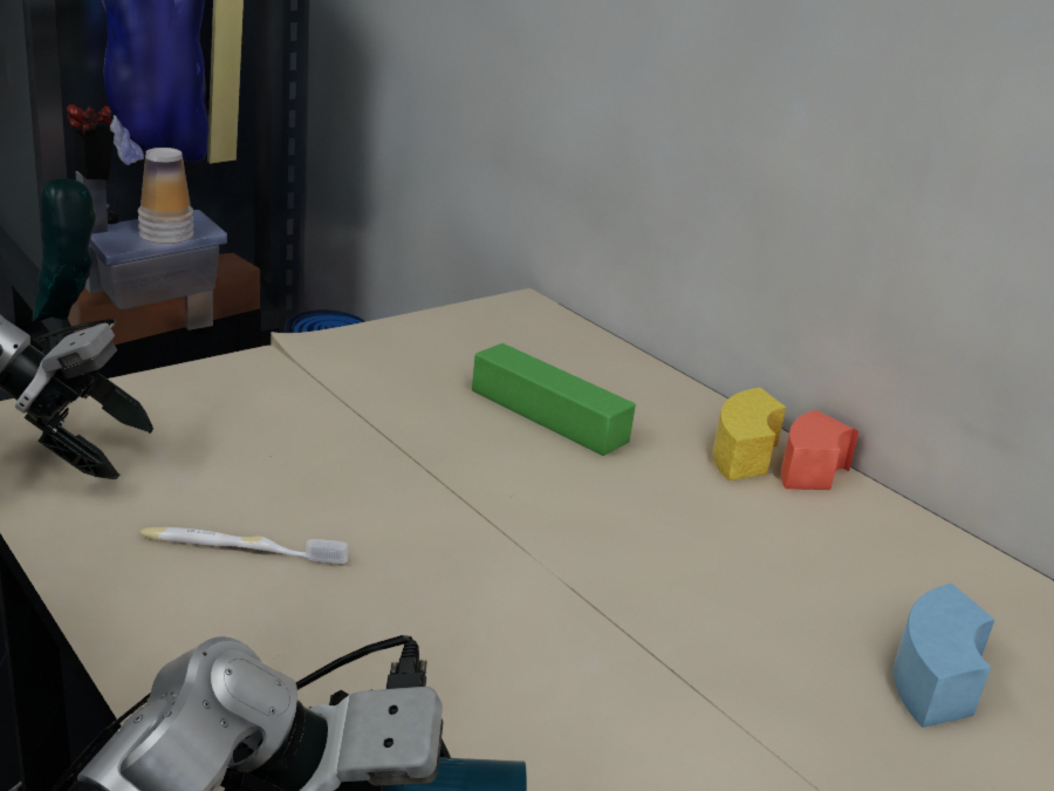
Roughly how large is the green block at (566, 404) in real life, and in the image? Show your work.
Physical size ~ 20.0 cm
Endpoints: (474, 363), (631, 434)
Size in the image = sqrt((631 - 474)**2 + (434 - 363)**2) = 172 px
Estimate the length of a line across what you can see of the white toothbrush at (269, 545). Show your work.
Physical size ~ 18.8 cm
Endpoints: (140, 532), (347, 553)
Size in the image = sqrt((347 - 140)**2 + (553 - 532)**2) = 208 px
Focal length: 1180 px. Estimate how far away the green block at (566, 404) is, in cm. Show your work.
Depth = focal length * physical size / size in the image = 1180 * 20.0 / 172 = 137.2 cm
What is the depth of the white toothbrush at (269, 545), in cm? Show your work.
Depth = focal length * physical size / size in the image = 1180 * 18.8 / 208 = 106.7 cm
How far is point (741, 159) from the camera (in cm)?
132.1
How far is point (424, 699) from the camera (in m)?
0.66
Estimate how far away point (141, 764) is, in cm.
59.8
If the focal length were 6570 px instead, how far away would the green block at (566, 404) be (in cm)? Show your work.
Depth = focal length * physical size / size in the image = 6570 * 20.0 / 172 = 764.0 cm
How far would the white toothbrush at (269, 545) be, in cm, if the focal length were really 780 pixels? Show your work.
Depth = focal length * physical size / size in the image = 780 * 18.8 / 208 = 70.5 cm
